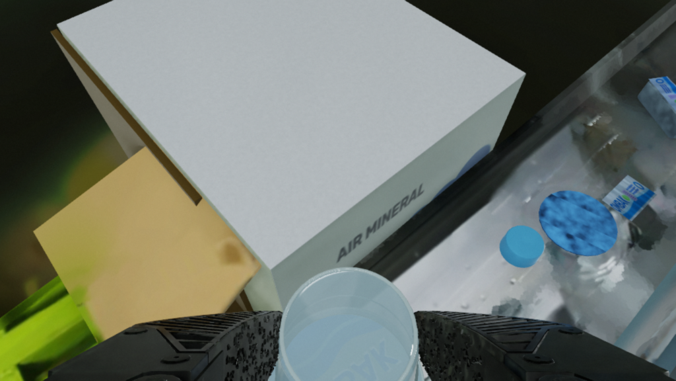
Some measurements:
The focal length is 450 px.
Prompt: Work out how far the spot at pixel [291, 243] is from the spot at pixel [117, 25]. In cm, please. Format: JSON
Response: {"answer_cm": 27.1}

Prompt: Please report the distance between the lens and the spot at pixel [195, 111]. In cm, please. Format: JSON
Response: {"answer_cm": 33.7}

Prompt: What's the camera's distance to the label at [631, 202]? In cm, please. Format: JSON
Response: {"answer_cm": 41.8}

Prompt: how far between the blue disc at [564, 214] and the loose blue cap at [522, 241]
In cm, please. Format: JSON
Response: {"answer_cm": 6.4}

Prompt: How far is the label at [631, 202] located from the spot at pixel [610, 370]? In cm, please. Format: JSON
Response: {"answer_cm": 41.2}

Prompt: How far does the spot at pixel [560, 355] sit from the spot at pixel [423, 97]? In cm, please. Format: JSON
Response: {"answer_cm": 28.2}

